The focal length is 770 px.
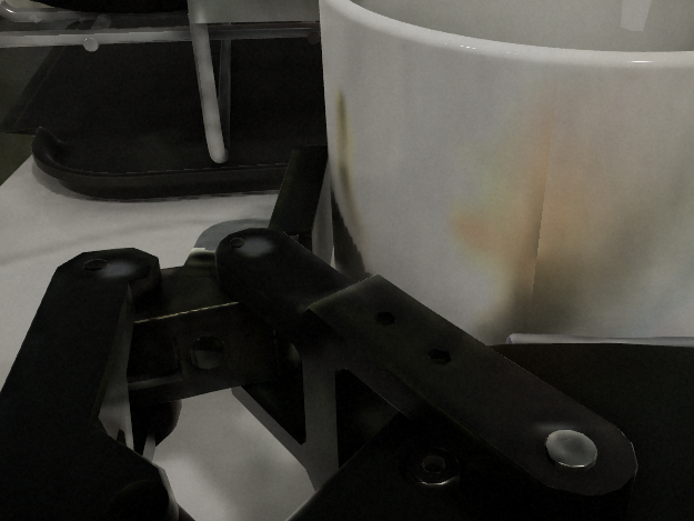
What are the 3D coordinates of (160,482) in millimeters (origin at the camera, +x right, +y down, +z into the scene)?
(-17, 21, 77)

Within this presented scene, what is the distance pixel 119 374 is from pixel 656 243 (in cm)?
7.4

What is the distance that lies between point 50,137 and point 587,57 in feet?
0.83

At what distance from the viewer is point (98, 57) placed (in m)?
0.41

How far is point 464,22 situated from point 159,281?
9.3 cm

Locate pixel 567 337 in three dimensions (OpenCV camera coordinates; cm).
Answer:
(3.0, 1.0, 10.2)

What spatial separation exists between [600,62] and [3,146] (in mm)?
618

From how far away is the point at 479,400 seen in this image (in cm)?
8.1

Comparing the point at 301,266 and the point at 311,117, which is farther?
the point at 311,117

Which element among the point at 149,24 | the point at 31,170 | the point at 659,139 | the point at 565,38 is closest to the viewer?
the point at 659,139

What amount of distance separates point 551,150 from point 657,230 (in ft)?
0.07

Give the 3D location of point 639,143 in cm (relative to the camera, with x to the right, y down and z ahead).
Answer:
(3.8, -1.5, 9.7)

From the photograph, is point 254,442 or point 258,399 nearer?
point 258,399

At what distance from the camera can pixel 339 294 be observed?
98 mm

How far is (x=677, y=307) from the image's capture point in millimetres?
115

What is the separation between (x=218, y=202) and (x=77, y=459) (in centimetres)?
20.4

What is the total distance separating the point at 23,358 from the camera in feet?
0.31

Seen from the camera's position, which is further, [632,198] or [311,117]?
[311,117]

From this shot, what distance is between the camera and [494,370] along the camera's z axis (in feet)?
0.28

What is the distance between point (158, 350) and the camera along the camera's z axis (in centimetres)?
11.3

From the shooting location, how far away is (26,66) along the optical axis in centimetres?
59.7

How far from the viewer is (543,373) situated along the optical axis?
0.308ft

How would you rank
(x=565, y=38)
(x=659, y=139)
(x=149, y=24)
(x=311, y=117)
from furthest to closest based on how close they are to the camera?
(x=149, y=24)
(x=311, y=117)
(x=565, y=38)
(x=659, y=139)
